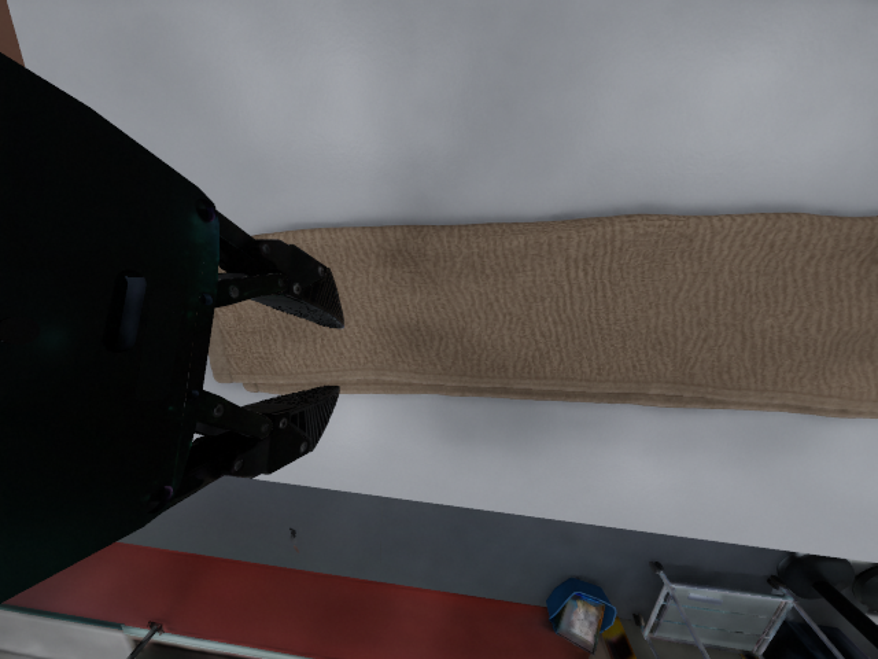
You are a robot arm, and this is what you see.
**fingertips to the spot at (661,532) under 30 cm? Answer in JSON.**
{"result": false}

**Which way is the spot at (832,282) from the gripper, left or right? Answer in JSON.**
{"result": "right"}

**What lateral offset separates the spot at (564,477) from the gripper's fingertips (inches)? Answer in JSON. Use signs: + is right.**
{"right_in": 8.0}

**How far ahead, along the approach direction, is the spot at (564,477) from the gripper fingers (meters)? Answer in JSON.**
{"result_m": 0.132}

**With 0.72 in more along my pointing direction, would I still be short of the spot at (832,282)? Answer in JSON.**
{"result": true}

